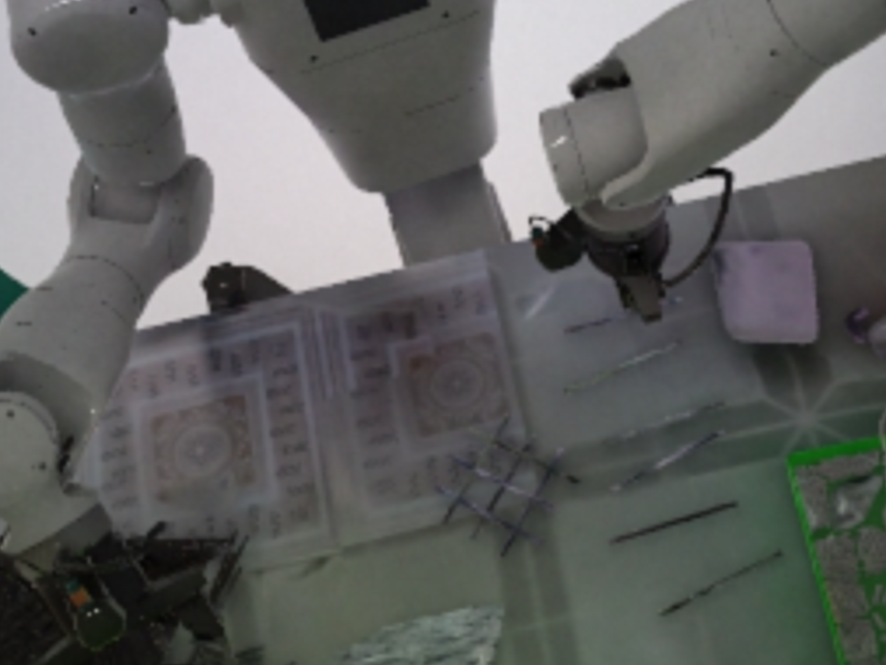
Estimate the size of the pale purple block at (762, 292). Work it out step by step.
Physical size ≈ 8.8 cm
Opposite edges: (717, 292), (815, 292)
Apparent size = 815 − 717 = 98 px
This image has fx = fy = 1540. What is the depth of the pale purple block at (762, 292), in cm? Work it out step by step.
Distance = focal length × physical size ÷ apparent size = 1540 × 8.8 ÷ 98 = 138.3 cm
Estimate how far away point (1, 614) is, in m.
1.370
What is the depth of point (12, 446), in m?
1.107
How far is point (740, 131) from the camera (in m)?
1.083
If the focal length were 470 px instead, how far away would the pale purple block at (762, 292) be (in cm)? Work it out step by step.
Distance = focal length × physical size ÷ apparent size = 470 × 8.8 ÷ 98 = 42.2 cm
